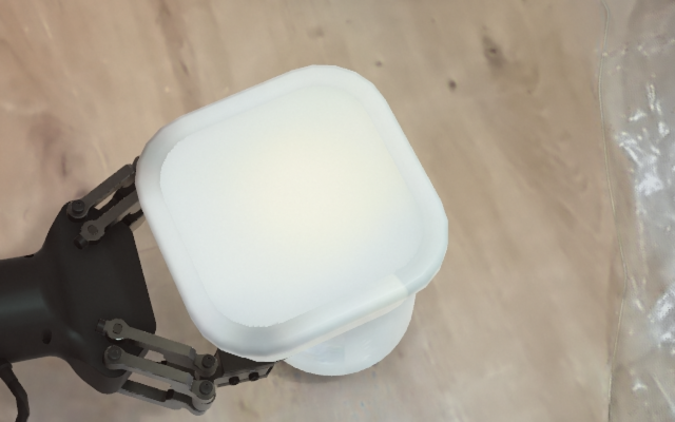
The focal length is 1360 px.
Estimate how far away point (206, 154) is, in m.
0.614
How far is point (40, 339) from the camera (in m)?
0.628
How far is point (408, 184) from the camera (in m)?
0.606
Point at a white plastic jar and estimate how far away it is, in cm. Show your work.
Position in the image: (273, 188)
Endpoints: (176, 285), (425, 173)
Size in pixels = sqrt((425 - 176)^2 + (285 - 173)^2) = 273 px
Real size ≈ 12.1 cm
Depth = focal length * real size / size in pixels = 1360 * 12.1 / 273 = 60.3 cm
